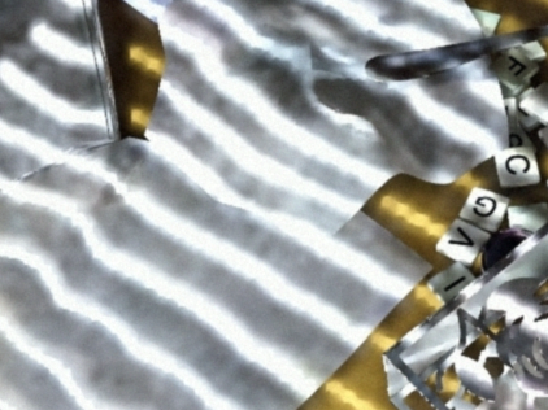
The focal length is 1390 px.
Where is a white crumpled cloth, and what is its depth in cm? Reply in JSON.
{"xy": [274, 103], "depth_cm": 65.9}
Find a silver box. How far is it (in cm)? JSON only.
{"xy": [510, 284], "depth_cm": 56.2}
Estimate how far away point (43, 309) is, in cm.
62.4
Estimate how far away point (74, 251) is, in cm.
64.4
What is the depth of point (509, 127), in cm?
65.8
